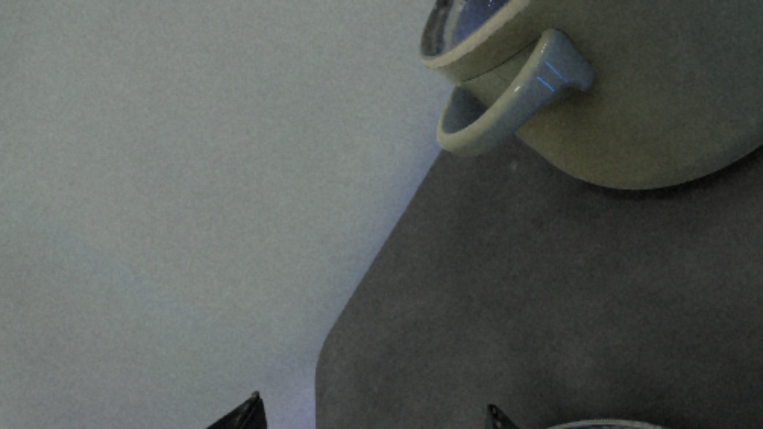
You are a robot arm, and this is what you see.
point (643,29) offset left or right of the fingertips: 0.08 metres to the right
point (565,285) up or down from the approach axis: down
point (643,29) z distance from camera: 0.12 metres
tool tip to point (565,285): 0.17 metres
